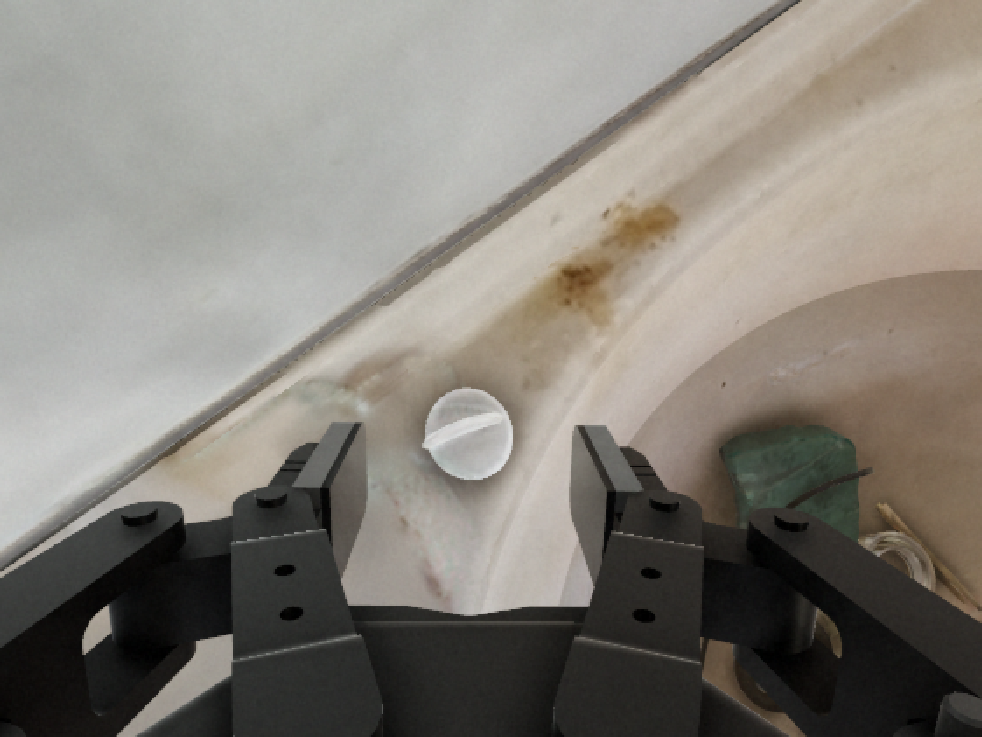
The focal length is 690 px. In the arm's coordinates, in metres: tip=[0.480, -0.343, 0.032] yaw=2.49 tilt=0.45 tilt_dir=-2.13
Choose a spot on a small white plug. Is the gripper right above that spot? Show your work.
Small white plug: pixel (461, 429)
Where the gripper would land: (474, 475)
Offset right in the picture ~ -0.003 m
Offset up in the picture ~ 0.012 m
Picture right, in the arm's axes = (cos(yaw), sin(yaw)) = (cos(2.49), sin(2.49)) = (-0.795, 0.606)
Picture up, in the arm's axes = (-sin(yaw), cos(yaw)) = (-0.606, -0.795)
Move = offset right * picture right + offset up * picture up = -0.003 * (-0.795, 0.606) + 0.012 * (-0.606, -0.795) = (-0.005, -0.011) m
Target = tip + move = (0.480, -0.343) + (-0.005, -0.011) = (0.475, -0.354) m
Length of the move = sqrt((-0.005)**2 + (-0.011)**2) = 0.012 m
Lined up (within 0.02 m)? 0.012 < 0.02, so yes
